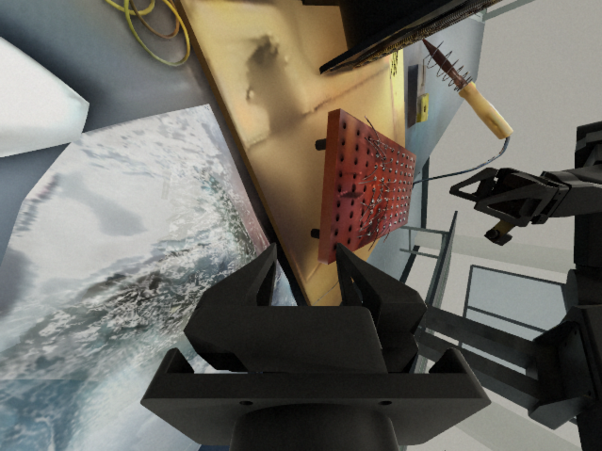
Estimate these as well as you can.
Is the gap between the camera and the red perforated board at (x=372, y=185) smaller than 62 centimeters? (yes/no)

Yes

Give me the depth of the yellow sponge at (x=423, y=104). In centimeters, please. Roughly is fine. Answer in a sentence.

Along the camera's viewing axis, the yellow sponge at (x=423, y=104) is 46 centimeters out.

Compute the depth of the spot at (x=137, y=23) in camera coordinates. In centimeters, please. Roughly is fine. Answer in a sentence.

The camera is separated from the spot at (x=137, y=23) by 11 centimeters.

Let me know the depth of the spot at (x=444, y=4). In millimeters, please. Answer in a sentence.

From where the picture was taken, the spot at (x=444, y=4) is about 128 millimeters away.

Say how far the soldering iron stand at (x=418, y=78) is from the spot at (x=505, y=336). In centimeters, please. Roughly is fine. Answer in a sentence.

The direct distance between the soldering iron stand at (x=418, y=78) and the spot at (x=505, y=336) works out to 69 centimeters.

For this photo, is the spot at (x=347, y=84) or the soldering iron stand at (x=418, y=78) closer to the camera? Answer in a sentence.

From the camera's viewpoint, the closer of the spot at (x=347, y=84) and the soldering iron stand at (x=418, y=78) is the spot at (x=347, y=84).

